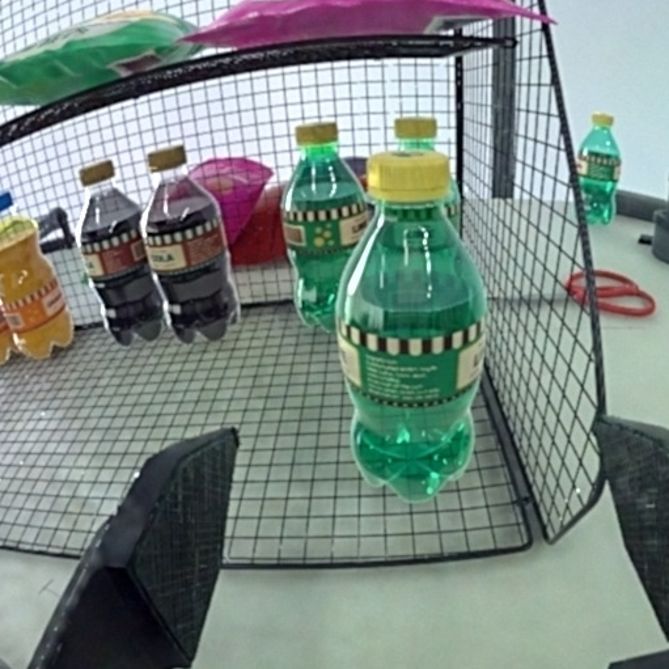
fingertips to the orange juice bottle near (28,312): 39.8 cm
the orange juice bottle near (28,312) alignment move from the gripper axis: 31.7 cm left, 4.2 cm down
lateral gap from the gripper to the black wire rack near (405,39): 0.2 cm right
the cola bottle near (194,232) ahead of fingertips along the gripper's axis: 22.7 cm
